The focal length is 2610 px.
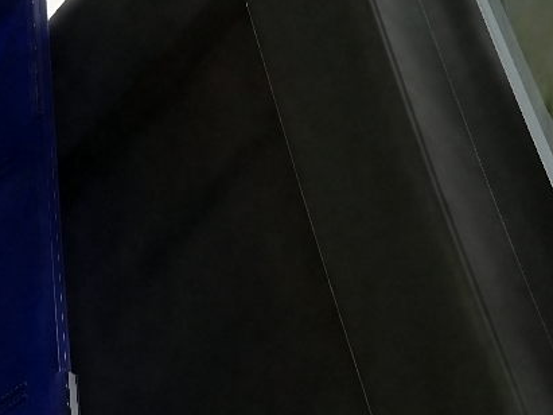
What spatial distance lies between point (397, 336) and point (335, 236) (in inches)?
1.94

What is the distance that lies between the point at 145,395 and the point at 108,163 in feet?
0.370

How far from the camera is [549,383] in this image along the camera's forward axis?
75.1cm

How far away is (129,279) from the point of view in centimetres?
94.3

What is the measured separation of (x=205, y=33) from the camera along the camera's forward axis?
3.146 ft

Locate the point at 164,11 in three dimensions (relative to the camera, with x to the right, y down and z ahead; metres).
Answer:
(-0.042, -0.073, 0.979)

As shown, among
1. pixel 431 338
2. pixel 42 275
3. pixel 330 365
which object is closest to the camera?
pixel 431 338

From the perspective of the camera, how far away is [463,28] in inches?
36.07

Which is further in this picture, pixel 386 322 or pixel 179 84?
pixel 179 84

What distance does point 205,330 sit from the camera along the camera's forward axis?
0.895 m

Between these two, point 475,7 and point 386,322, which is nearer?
point 386,322

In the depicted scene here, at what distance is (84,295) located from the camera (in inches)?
37.92

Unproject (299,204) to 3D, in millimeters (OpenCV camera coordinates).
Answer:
(8, -1, 880)

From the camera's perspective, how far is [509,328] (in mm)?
757

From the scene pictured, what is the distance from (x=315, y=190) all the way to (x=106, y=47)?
0.692ft

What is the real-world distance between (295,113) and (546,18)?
9.3cm

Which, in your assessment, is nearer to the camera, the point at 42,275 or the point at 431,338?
the point at 431,338

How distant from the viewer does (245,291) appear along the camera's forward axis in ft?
2.905

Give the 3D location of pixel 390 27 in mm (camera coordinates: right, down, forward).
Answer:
(37, -58, 847)

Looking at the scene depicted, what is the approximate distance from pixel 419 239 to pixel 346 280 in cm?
2.6

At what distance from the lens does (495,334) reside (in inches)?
29.40

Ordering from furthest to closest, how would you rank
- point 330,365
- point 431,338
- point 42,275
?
point 42,275 > point 330,365 > point 431,338

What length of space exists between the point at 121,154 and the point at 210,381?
130mm
